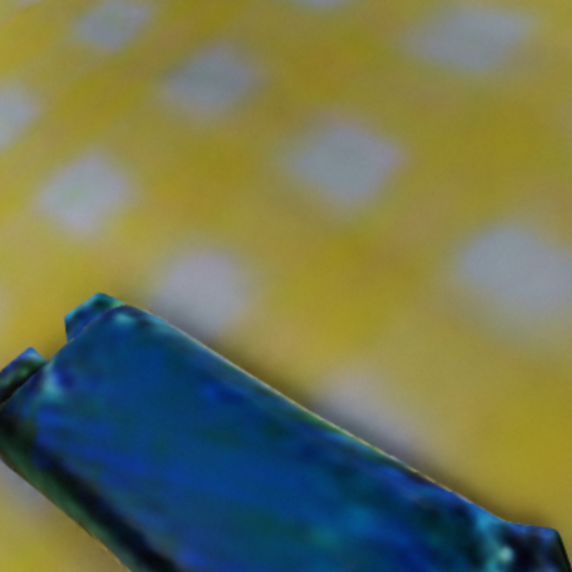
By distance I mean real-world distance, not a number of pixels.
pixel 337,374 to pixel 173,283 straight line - 0.049 metres.
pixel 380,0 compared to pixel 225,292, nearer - Pixel 225,292.
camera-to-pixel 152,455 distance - 0.097 metres.
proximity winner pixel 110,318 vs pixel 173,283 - Pixel 110,318.
